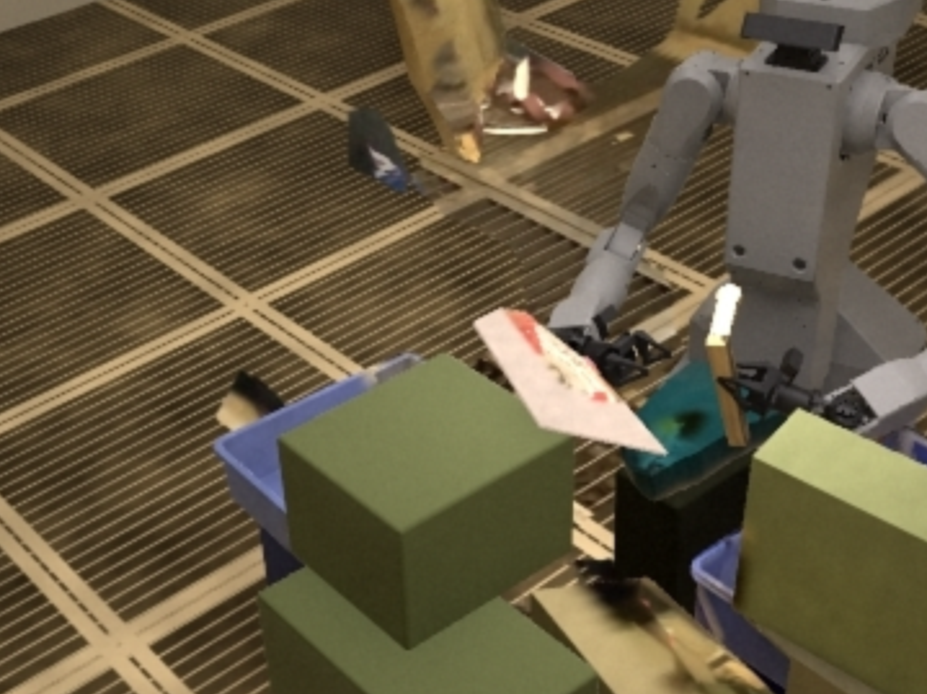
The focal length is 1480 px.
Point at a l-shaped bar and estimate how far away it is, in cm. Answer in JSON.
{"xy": [724, 362], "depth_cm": 257.8}
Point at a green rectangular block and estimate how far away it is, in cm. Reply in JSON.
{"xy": [825, 517], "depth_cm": 216.0}
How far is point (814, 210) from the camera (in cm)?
277.4
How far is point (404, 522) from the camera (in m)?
2.18
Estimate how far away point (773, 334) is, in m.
3.04
